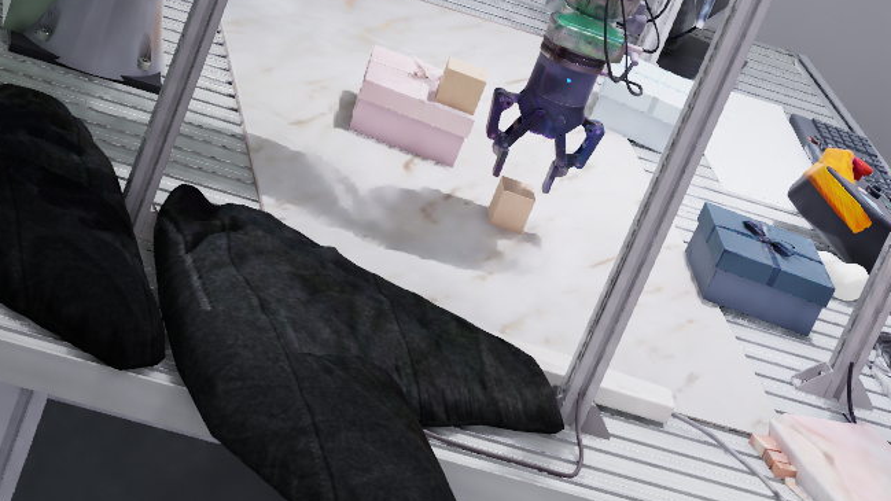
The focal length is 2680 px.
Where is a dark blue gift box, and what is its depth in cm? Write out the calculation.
Position in the image: (737, 290)
Edge pixels: (685, 251), (809, 333)
Size in the image = sqrt((809 - 685)^2 + (333 - 251)^2) = 149 px
Physical size: about 19.3 cm
Depth = focal length * physical size / size in the image = 2680 * 19.3 / 149 = 347.1 cm
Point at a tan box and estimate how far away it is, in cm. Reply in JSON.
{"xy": [514, 209], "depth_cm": 325.1}
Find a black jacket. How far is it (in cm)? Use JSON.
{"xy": [33, 176], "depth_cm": 277.1}
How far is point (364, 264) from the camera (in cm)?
301.7
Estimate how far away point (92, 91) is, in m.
3.24
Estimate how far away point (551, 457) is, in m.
2.74
